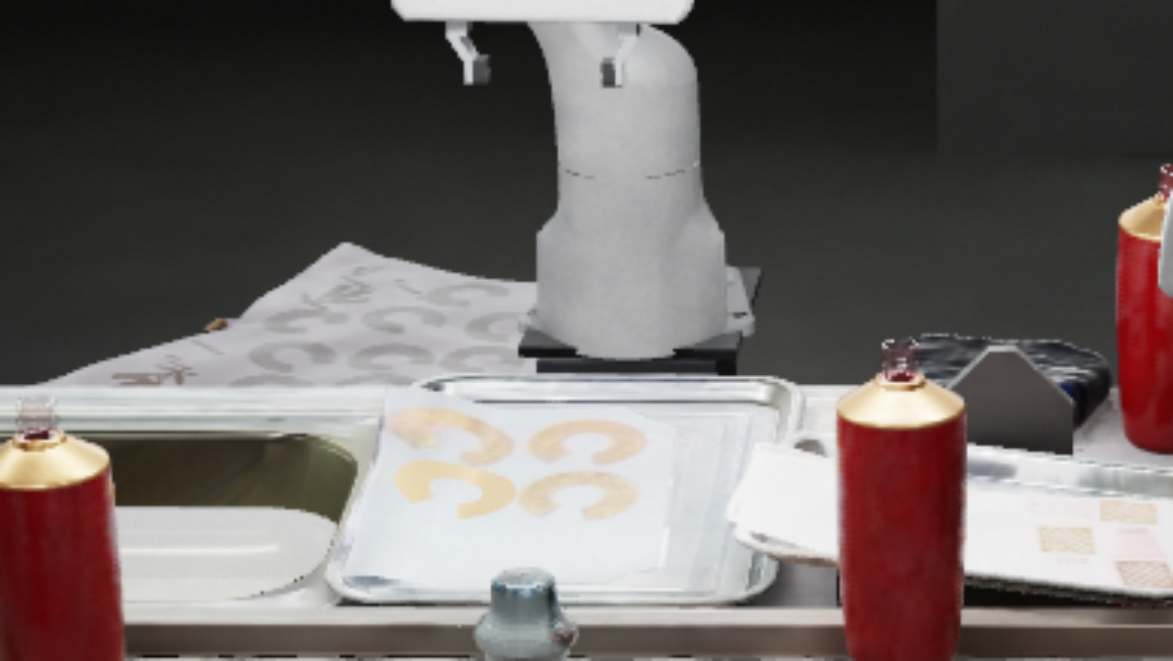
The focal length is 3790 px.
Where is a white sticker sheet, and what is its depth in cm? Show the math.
Position in the image: (577, 535)
Opposite edges: (367, 481), (666, 508)
Size in pixels = √((666 − 367)² + (508 − 481)²) = 300 px
Real size ≈ 21.1 cm
Distance = focal length × real size ÷ size in pixels = 3790 × 21.1 ÷ 300 = 266.6 cm
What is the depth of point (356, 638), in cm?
240.4
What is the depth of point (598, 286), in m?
2.923
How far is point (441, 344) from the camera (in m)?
3.643
